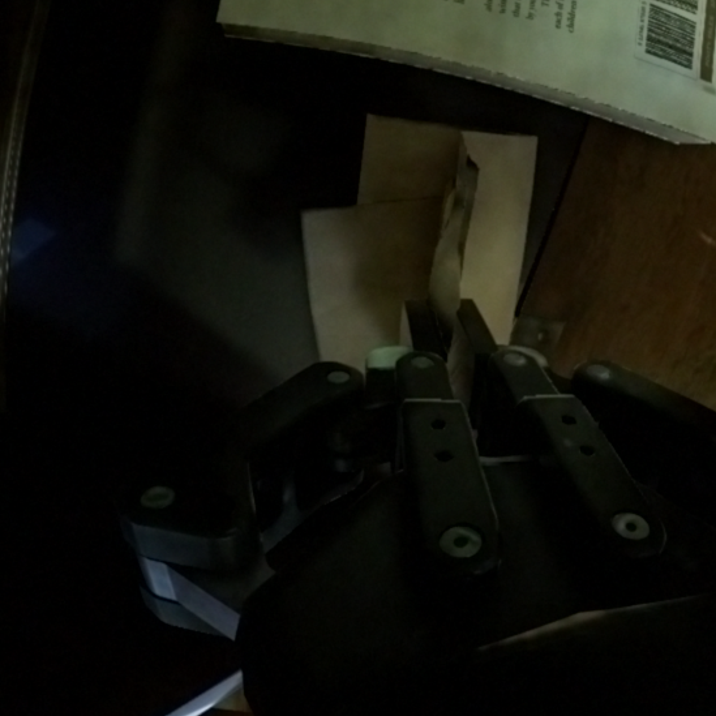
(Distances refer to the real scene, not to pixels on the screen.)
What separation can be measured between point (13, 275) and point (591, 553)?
239 millimetres

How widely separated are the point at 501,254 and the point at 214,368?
0.429 ft

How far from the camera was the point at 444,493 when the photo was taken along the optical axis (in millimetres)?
82

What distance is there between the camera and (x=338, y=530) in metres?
0.09

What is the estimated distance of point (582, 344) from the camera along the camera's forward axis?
27.4 centimetres

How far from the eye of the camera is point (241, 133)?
8.16 inches

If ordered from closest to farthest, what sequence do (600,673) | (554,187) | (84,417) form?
(600,673) → (554,187) → (84,417)

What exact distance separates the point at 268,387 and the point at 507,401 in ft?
0.53

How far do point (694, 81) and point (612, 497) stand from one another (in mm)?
189

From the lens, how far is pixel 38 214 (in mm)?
210

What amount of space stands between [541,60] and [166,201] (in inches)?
5.90

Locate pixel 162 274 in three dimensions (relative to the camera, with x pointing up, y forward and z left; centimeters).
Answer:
(3.4, 22.8, 8.0)

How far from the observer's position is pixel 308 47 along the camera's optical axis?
195 mm

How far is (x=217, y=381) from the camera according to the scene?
0.830 ft

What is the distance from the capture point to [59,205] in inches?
8.25

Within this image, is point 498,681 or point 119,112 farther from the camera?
point 119,112

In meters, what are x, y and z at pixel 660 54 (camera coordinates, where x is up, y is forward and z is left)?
(0.114, 0.180, -0.115)

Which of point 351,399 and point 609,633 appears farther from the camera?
point 351,399

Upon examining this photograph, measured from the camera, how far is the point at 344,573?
0.252 ft

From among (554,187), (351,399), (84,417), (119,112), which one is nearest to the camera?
(351,399)

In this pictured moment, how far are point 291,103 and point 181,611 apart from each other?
18.0 cm

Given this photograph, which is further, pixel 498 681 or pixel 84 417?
pixel 84 417

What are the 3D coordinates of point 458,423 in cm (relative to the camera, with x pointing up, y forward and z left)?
(-1.1, 9.8, -1.7)
